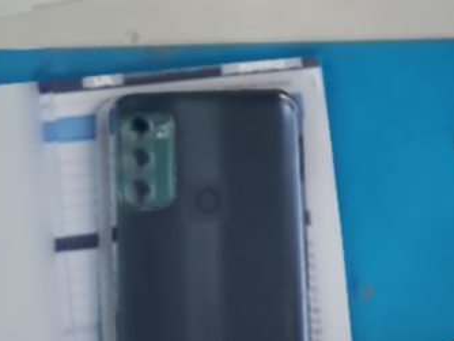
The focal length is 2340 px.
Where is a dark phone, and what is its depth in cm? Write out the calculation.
Pixel: (207, 324)
Edges: (111, 246), (302, 238)
Span in the image = sqrt((302 - 111)^2 + (246 - 238)^2) = 191 px
Actual span ≈ 7.5 cm
Distance from the camera = focal length * actual span / span in the image = 2340 * 7.5 / 191 = 91.9 cm
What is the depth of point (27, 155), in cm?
92.3
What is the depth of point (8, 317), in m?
0.918
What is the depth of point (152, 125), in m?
0.916
